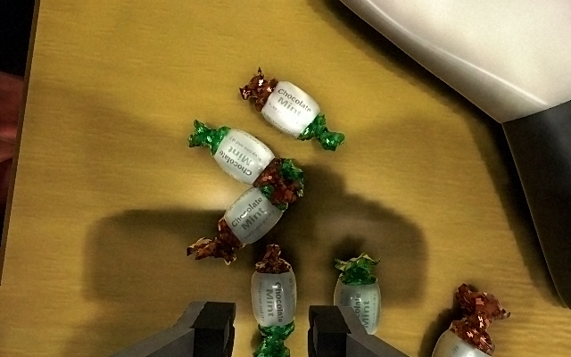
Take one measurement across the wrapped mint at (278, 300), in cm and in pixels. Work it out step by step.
Actual size ≈ 1.8 cm
Opposite edges: (251, 300), (295, 300)
Size in pixels = 295 − 251 = 44 px
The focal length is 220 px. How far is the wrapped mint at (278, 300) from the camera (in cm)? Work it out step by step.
Distance from the camera = focal length × actual size ÷ size in pixels = 220 × 1.8 ÷ 44 = 9.0 cm
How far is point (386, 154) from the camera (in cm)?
10.7
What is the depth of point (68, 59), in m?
0.10
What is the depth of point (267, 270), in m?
0.09
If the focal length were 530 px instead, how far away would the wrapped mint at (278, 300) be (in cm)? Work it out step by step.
Distance from the camera = focal length × actual size ÷ size in pixels = 530 × 1.8 ÷ 44 = 21.7 cm
